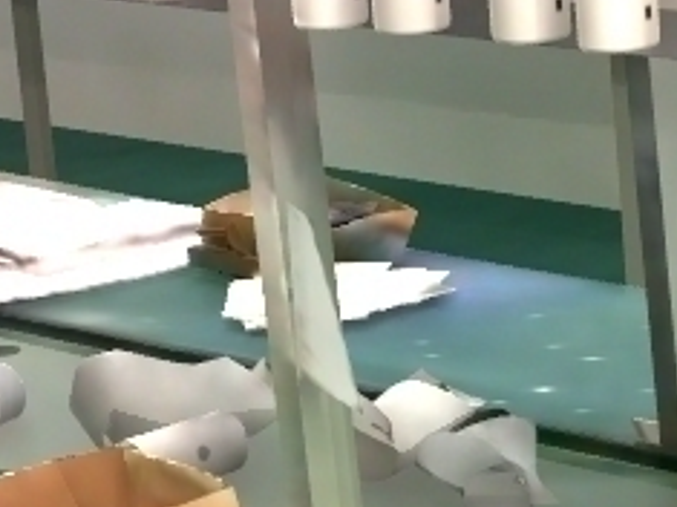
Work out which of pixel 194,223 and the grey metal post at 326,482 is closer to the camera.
The grey metal post at 326,482
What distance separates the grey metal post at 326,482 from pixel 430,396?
0.31 m
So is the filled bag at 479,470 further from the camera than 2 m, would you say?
Yes
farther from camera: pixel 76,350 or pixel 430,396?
Pixel 76,350
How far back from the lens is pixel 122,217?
3.36 m
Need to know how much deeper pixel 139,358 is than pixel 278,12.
0.43 m
